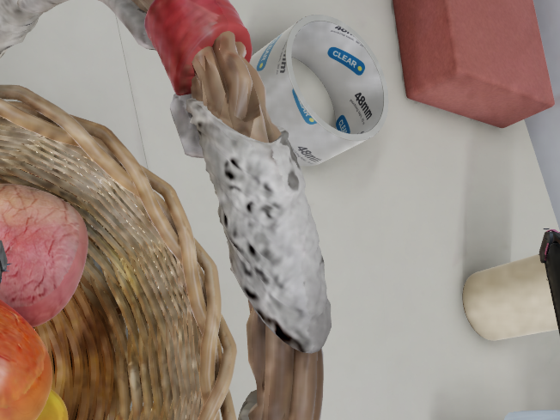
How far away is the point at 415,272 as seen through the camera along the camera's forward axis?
0.540 meters

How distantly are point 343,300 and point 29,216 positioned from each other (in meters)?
0.245

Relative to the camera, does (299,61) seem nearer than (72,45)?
No

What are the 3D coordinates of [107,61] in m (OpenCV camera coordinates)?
(-0.098, -0.085, 0.429)

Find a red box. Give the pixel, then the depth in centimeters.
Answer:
(475, 33), 58.1 centimeters

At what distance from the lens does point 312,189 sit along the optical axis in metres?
0.501

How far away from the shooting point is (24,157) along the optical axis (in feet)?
1.041

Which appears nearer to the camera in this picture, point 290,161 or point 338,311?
point 290,161

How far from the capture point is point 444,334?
0.540m

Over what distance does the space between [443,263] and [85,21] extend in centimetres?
30.4

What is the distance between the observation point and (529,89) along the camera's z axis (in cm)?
60.6

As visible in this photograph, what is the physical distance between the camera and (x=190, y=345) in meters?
0.306

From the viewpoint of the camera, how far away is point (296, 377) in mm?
120

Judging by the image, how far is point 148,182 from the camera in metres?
0.286

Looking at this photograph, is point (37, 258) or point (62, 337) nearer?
point (37, 258)

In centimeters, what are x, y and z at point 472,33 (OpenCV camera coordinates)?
(14.5, -13.3, 57.8)

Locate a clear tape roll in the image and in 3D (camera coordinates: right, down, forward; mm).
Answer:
(351, 62), at (48, -100, 514)

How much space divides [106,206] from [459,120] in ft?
1.254
